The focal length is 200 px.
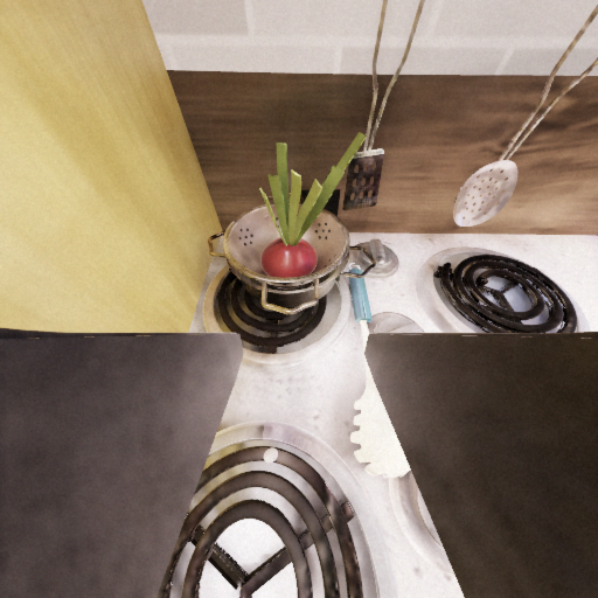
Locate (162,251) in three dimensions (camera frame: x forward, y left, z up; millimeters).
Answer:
(144, 96, 33)

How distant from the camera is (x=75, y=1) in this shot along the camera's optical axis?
8.8 cm

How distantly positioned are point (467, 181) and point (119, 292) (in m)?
0.239

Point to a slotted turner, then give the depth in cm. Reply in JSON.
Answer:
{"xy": [371, 158], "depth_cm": 15.5}

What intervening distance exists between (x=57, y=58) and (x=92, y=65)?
0.019m

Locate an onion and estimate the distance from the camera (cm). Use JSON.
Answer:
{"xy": [289, 252], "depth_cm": 16.0}

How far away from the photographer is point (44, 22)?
7.7cm

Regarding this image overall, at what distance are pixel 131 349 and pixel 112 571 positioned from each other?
31mm

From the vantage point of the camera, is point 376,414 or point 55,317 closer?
point 55,317

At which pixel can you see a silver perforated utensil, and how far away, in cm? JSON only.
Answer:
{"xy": [498, 196], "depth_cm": 16.2}

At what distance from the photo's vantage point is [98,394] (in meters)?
0.026

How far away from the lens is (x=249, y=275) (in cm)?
13.4

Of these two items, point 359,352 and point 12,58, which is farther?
point 359,352

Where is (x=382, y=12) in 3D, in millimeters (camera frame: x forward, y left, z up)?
(101, -41, 142)

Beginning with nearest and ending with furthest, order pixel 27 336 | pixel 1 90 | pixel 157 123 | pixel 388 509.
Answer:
pixel 27 336, pixel 1 90, pixel 388 509, pixel 157 123

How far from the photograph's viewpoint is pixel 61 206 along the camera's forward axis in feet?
0.268

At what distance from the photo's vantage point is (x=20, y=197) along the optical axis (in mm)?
70

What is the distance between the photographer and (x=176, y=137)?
0.160m

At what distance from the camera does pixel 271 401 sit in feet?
0.474
